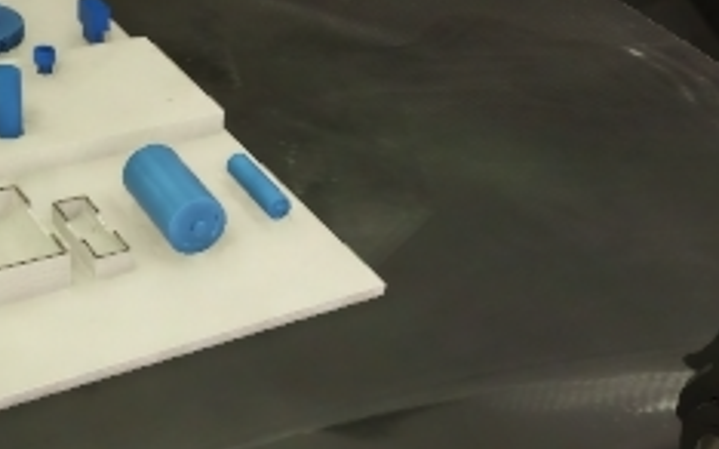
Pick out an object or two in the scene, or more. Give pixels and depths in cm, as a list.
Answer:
- blue peg (10, 87): 71.1 cm
- thin blue rod (281, 210): 70.8 cm
- large blue cylinder (158, 176): 67.8 cm

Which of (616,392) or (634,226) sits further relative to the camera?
(634,226)

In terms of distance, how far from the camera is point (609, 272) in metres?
0.716

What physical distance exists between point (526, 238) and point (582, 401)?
0.451 ft

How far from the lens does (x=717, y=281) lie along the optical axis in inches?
28.34

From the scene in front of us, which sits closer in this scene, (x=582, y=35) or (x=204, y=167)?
(x=204, y=167)

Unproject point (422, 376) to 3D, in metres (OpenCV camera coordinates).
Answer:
(0.030, 0.071, 0.624)

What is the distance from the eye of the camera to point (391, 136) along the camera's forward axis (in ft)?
2.674

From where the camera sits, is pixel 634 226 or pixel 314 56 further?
pixel 314 56

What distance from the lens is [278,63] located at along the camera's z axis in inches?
34.70

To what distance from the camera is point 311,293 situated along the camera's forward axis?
66.0 cm

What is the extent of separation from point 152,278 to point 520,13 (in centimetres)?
44.1

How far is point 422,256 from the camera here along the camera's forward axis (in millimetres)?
709

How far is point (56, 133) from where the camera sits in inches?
28.98

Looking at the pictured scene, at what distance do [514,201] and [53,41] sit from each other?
12.38 inches

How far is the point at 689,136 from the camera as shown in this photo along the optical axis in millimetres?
858

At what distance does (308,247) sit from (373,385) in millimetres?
106

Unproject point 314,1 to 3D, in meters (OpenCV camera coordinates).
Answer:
(-0.032, -0.160, 0.970)
